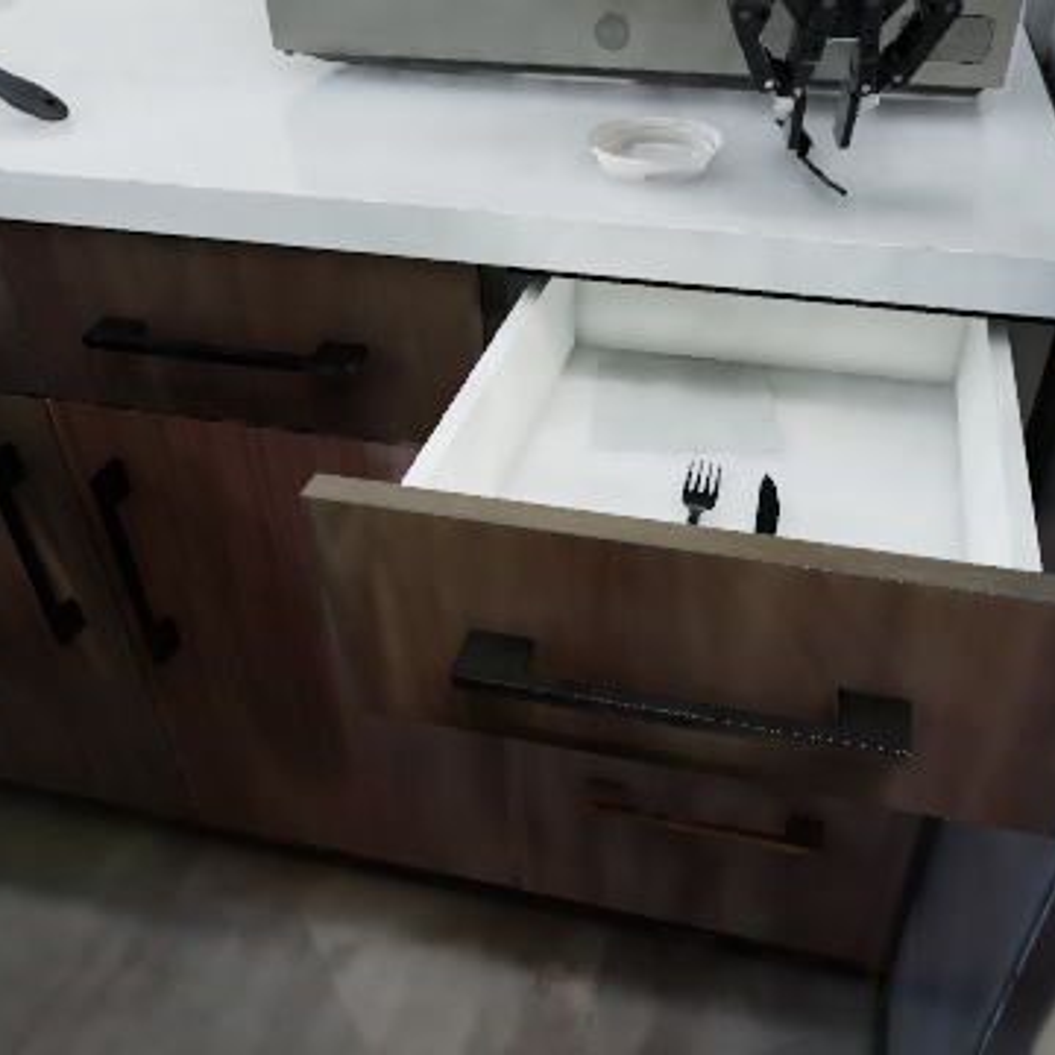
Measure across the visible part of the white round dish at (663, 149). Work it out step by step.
True span ≈ 8.9 cm
Edges: (591, 149), (717, 149)
Span in pixels = 717 − 591 = 126 px
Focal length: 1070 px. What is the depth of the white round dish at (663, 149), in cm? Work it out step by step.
Depth = focal length × true span ÷ span in pixels = 1070 × 8.9 ÷ 126 = 75.6 cm
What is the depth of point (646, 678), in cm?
53.8
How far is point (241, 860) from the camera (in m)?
1.313
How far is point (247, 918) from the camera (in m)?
1.249
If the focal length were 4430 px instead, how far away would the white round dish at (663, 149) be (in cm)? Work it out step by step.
Depth = focal length × true span ÷ span in pixels = 4430 × 8.9 ÷ 126 = 312.9 cm
